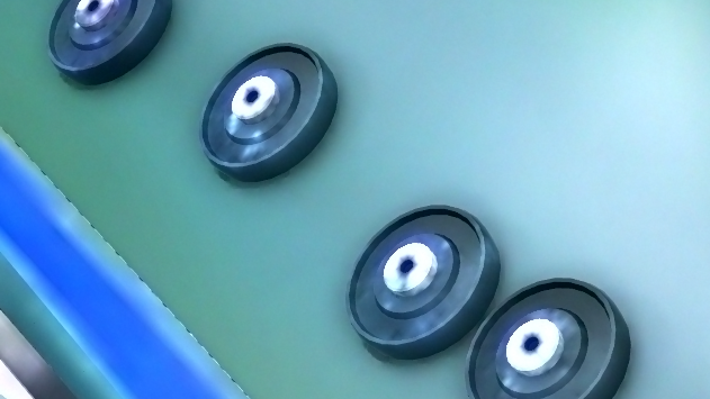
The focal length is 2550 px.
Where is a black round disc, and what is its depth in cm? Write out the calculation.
Position in the image: (259, 144)
Edge pixels: (214, 166), (321, 59)
Size in the image = √((321 - 214)² + (166 - 59)²) = 151 px
Physical size ≈ 7.5 cm
Depth = focal length · physical size / size in the image = 2550 · 7.5 / 151 = 126.7 cm
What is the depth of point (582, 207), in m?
1.152
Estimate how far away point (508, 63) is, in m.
1.221
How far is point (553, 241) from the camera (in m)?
1.152
